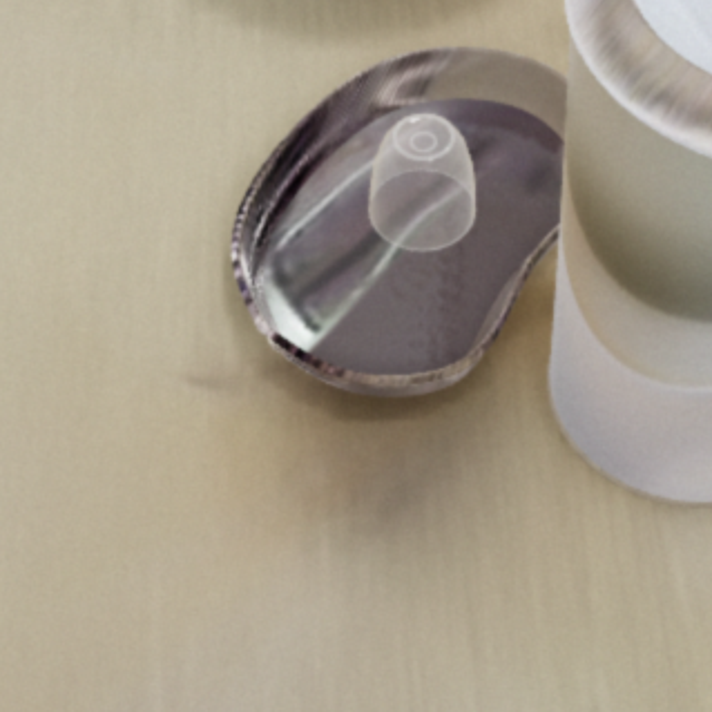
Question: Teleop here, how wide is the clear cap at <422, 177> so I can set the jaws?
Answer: Something like 4.3 cm.

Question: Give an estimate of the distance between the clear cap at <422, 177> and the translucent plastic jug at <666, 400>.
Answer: Just about 15.6 cm.

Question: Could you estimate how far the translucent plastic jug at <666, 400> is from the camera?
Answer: It's roughly 55.8 cm from the lens.

